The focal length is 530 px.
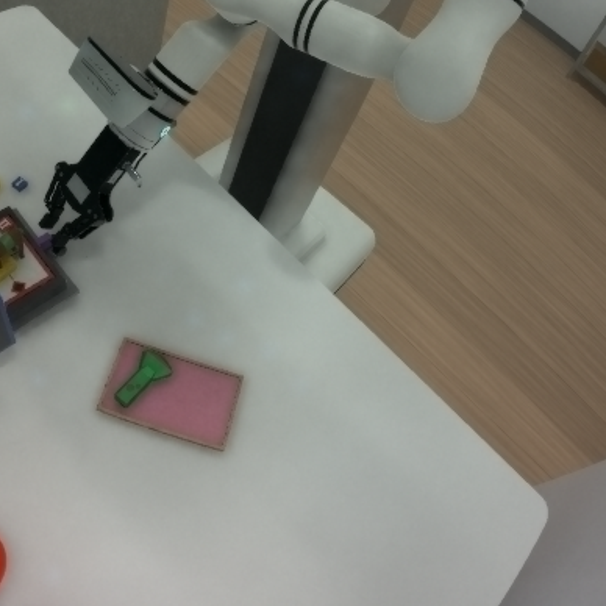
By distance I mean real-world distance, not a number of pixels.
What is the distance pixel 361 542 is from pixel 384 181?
5.176ft

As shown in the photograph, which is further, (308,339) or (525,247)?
(525,247)

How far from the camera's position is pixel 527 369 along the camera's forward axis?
1738 mm

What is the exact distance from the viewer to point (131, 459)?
51.3 cm

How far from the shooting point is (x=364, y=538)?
557 mm

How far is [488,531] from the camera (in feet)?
1.986

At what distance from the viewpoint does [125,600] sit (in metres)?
0.446

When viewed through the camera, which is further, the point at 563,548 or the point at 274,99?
the point at 274,99

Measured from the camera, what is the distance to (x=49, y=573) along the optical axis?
430mm

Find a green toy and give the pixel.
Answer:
(155, 372)

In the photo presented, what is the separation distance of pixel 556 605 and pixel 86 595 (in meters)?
0.505

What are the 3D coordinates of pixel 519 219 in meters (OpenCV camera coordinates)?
(0.925, -0.313, 2.112)

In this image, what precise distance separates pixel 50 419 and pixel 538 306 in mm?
1812

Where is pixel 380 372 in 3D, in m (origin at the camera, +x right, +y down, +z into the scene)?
(0.098, 0.089, 0.663)

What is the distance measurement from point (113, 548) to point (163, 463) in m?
0.105

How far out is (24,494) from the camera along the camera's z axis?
17.93 inches

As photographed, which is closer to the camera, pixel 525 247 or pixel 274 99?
pixel 274 99

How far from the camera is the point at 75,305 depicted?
56.6 cm
